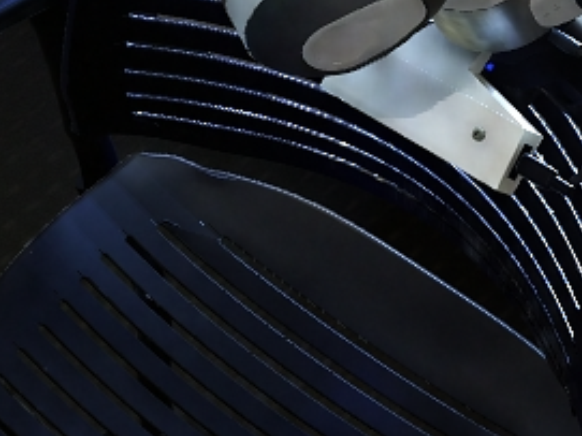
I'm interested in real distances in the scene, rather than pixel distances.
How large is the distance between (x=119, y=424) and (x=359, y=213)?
2.395 ft

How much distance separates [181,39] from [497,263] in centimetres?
26.4

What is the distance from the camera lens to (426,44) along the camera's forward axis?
2.33m

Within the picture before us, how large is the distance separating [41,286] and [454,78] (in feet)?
2.42

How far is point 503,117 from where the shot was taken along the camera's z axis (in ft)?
7.48

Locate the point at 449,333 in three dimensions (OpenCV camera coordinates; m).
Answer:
(0.112, 0.082, 2.960)

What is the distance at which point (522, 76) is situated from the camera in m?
2.34

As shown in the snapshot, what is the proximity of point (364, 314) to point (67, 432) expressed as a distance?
229 mm

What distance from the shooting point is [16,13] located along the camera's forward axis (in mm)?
2820

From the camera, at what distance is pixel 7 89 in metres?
3.73

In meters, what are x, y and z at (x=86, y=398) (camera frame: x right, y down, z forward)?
(-0.143, 0.126, 2.950)

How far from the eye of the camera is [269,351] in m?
2.98

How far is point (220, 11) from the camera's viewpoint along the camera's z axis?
2.83 metres

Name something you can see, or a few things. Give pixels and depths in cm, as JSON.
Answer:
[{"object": "black office chair", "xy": [327, 258], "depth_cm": 300.6}]

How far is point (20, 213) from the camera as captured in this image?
11.959 ft
